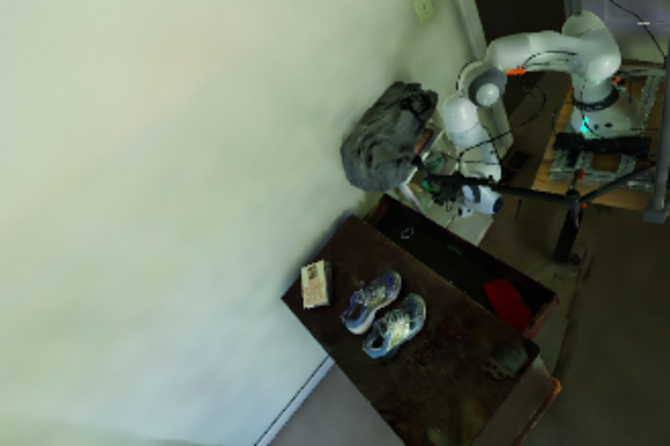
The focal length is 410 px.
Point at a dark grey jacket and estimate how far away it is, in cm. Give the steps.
Pixel: (400, 115)
Opposite edges: (359, 189), (412, 83)
Apparent size = sqrt((412 - 359)^2 + (189 - 83)^2) = 119 px
True size: about 48.7 cm
Depth = focal length * true size / apparent size = 410 * 48.7 / 119 = 167.8 cm
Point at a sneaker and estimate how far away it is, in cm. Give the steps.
Pixel: (365, 310)
Opposite edges: (346, 327), (395, 271)
Apparent size = sqrt((395 - 346)^2 + (327 - 271)^2) = 74 px
True size: about 26.7 cm
Depth = focal length * true size / apparent size = 410 * 26.7 / 74 = 147.9 cm
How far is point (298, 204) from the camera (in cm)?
168.9
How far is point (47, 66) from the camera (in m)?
1.008
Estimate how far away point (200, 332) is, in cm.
167.2
